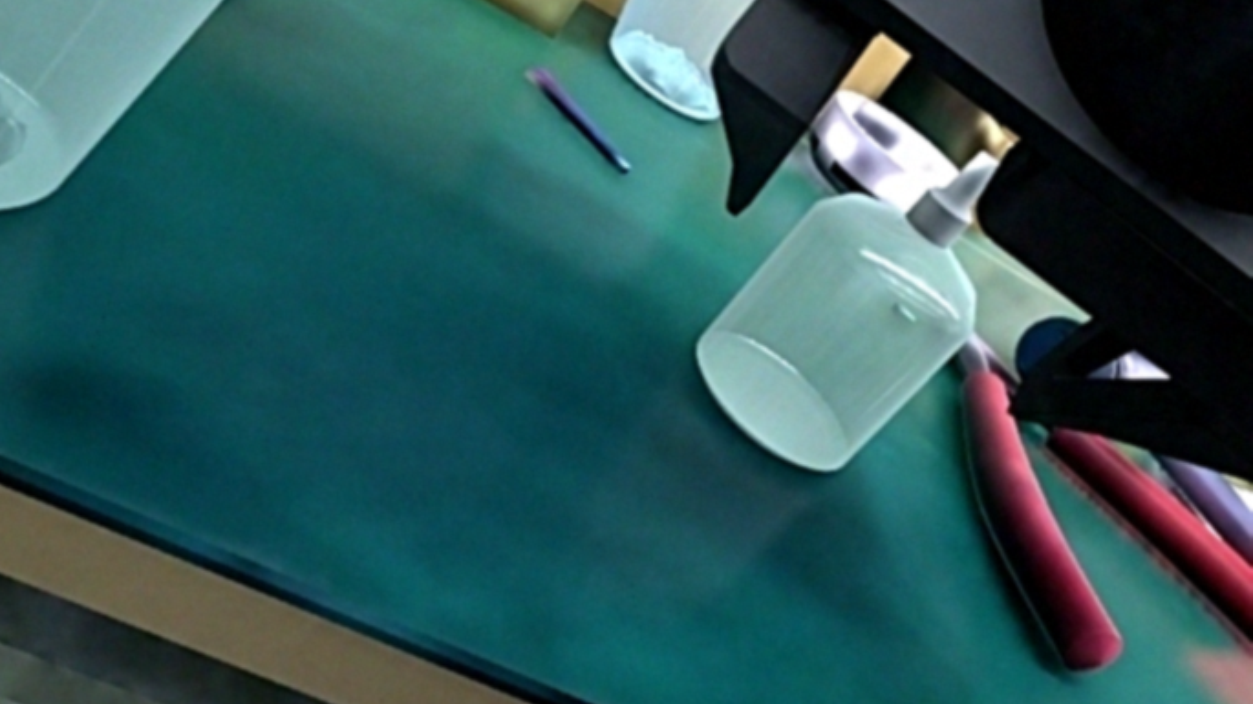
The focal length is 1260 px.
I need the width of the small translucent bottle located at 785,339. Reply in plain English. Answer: My estimate is 58 mm.
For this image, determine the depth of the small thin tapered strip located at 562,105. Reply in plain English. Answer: Roughly 378 mm from the viewpoint.
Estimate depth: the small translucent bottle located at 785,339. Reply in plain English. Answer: Close to 278 mm.
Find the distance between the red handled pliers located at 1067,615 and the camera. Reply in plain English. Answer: Depth: 288 mm.
